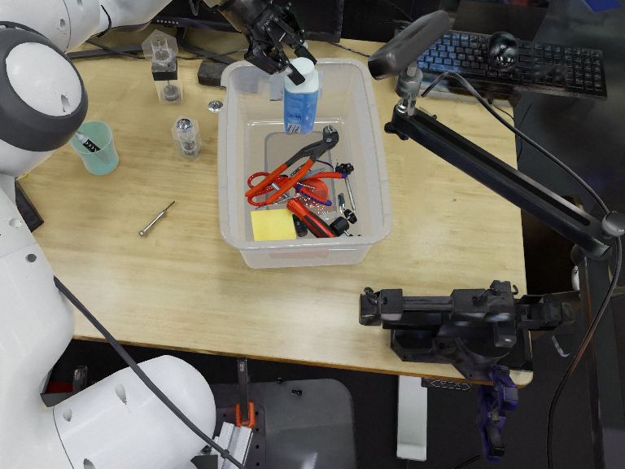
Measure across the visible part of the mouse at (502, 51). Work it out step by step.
True span ~ 5.9 cm
Endpoints: (488, 51), (518, 51)
Span in pixels = 518 - 488 = 30 px
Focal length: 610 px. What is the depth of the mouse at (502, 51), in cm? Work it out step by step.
Depth = focal length * true span / span in pixels = 610 * 5.9 / 30 = 120.0 cm
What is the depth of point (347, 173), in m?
1.182
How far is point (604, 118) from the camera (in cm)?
167.1
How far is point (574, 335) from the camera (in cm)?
95.3
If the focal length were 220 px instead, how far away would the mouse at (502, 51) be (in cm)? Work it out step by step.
Depth = focal length * true span / span in pixels = 220 * 5.9 / 30 = 43.3 cm
